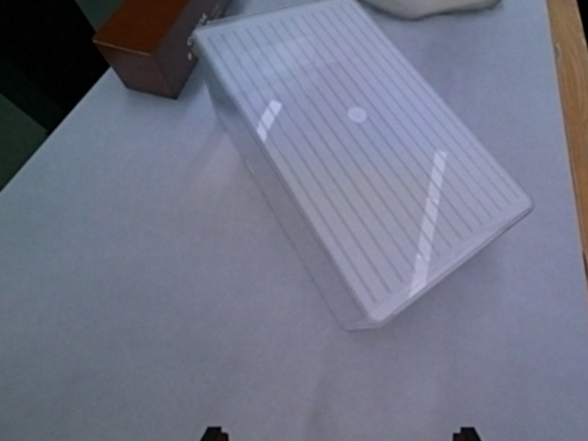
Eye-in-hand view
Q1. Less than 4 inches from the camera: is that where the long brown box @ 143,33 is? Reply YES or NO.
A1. NO.

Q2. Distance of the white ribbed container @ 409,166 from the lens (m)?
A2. Roughly 0.178 metres from the viewpoint.

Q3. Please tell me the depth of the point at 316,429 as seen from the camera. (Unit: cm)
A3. Looks like 20.0 centimetres.

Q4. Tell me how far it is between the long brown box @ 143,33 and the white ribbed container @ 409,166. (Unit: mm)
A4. Roughly 241 millimetres.

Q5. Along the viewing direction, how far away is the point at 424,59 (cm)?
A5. Maybe 31.4 centimetres.

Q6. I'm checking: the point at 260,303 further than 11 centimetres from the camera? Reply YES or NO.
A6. YES.

